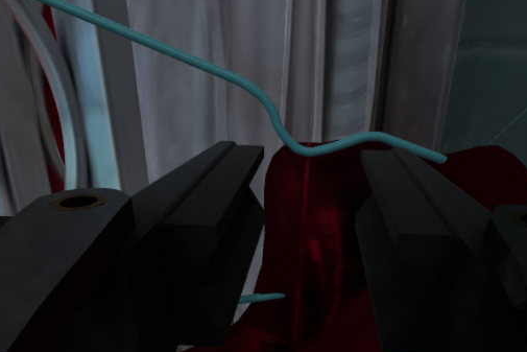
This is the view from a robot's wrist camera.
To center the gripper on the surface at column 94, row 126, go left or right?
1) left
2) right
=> 1) left
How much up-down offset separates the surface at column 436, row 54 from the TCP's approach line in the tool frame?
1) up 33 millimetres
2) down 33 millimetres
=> 1) up 33 millimetres
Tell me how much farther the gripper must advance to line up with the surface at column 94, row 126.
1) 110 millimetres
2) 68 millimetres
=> 1) 110 millimetres
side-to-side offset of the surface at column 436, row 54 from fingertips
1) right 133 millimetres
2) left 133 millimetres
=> 1) right 133 millimetres
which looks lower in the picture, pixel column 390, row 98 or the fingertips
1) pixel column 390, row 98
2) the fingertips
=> 2) the fingertips
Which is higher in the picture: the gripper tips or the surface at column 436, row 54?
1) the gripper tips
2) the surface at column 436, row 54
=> 2) the surface at column 436, row 54
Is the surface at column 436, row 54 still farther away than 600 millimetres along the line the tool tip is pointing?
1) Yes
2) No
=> 2) No
